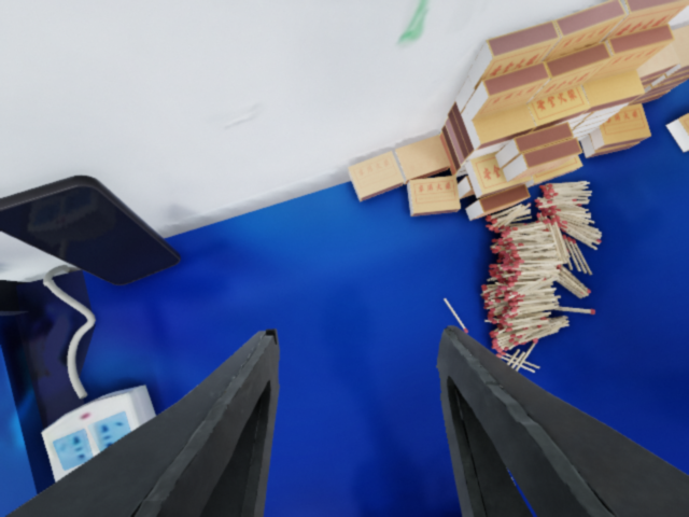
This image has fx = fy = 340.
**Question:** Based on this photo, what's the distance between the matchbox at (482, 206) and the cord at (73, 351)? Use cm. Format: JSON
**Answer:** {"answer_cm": 43.5}

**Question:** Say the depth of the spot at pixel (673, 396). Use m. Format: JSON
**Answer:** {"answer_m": 0.349}

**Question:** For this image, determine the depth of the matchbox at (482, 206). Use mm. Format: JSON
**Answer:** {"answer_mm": 332}

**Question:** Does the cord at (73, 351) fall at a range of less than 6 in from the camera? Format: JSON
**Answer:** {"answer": false}

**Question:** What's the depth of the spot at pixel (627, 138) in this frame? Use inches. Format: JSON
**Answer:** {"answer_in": 13.7}

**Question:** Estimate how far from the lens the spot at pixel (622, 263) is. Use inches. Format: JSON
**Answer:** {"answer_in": 14.3}

